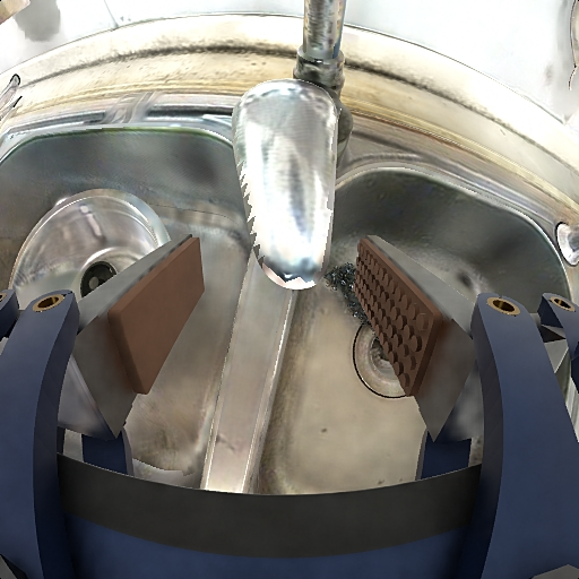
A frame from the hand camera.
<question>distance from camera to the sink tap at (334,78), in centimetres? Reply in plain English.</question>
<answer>Close to 12.1 centimetres.</answer>
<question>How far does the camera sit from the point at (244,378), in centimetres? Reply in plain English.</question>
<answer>That's 15.9 centimetres.</answer>
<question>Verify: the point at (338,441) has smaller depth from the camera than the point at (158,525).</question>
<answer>Nope</answer>
